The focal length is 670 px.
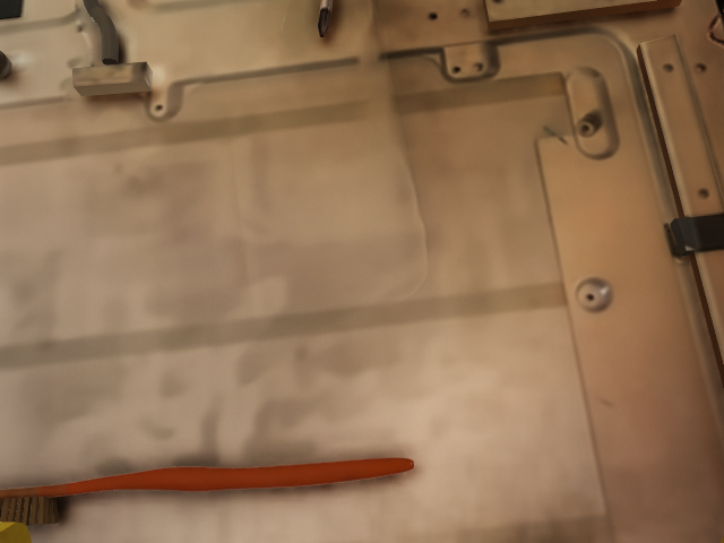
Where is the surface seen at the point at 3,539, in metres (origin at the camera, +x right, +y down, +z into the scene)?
(-0.046, 0.034, 0.086)

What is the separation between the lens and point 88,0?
0.354m

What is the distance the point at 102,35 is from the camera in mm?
345

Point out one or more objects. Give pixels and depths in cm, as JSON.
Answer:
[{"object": "orange brush", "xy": [40, 507], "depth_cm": 26.8}]

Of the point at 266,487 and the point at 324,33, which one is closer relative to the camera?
the point at 266,487

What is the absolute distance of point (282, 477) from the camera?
10.37 inches

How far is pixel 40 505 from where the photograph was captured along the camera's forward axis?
26.8 cm

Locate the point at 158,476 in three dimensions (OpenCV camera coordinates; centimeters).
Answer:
(-8.1, 8.2, 26.8)

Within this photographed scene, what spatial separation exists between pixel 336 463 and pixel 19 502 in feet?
0.421

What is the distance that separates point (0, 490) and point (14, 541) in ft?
0.707

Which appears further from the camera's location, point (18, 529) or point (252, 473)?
point (252, 473)

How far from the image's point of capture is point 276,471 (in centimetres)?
26.5

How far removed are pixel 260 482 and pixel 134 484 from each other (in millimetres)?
52

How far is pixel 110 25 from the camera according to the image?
0.346 metres

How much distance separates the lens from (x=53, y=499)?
277 mm

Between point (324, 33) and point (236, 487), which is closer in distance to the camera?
point (236, 487)

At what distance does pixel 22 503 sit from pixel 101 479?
0.105 ft

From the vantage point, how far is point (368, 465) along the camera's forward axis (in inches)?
10.32
